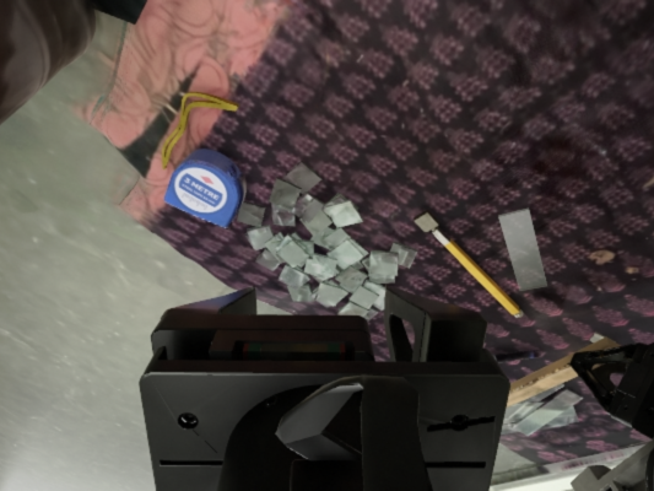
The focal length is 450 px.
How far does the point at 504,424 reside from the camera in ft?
2.119

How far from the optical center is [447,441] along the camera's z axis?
0.129 metres

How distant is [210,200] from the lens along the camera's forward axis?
43.1cm

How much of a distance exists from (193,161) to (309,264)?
16.5 cm

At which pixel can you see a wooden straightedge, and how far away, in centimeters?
(540, 382), 46.1 centimeters

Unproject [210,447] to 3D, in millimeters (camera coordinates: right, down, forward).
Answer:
(-33, 58, 127)

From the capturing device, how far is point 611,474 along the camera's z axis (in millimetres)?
347

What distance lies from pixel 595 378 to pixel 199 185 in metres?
0.399

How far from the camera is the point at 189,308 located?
0.492 ft

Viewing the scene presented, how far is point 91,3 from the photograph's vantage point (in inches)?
14.63

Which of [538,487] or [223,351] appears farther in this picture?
[538,487]

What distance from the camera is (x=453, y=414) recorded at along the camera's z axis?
12.5 cm

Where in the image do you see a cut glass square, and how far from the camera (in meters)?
(288, 199), 0.449 meters

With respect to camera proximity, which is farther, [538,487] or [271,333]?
[538,487]

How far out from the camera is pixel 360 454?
0.303 ft

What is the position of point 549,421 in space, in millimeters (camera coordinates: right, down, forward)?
(300, 239, 617)

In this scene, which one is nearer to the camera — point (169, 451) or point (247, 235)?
point (169, 451)

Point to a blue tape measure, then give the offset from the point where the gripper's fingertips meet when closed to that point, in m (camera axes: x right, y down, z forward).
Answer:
(221, 185), offset (-0.096, -0.083, 0.196)

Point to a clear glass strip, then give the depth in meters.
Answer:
(512, 221), 0.427 meters

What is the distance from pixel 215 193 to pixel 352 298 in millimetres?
199

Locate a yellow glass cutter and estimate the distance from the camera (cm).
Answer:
(426,225), 43.7 cm

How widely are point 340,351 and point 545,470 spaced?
0.794m
